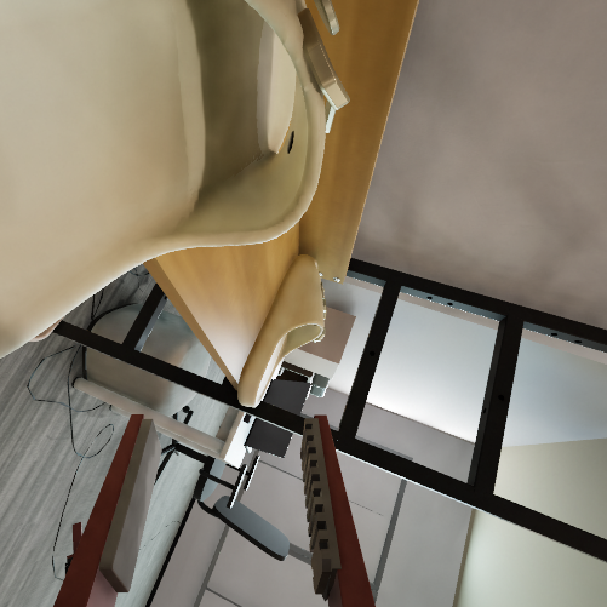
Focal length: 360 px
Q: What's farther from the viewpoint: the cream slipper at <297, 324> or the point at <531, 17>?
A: the cream slipper at <297, 324>
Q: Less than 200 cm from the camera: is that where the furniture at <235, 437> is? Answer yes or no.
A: yes
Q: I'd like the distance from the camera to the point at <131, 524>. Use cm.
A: 8.5 cm
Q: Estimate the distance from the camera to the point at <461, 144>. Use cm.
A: 41.2 cm
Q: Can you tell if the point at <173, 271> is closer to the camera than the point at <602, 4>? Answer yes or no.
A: yes
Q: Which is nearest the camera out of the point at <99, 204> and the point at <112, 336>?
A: the point at <99, 204>
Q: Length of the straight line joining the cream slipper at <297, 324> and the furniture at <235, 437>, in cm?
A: 102.1 cm
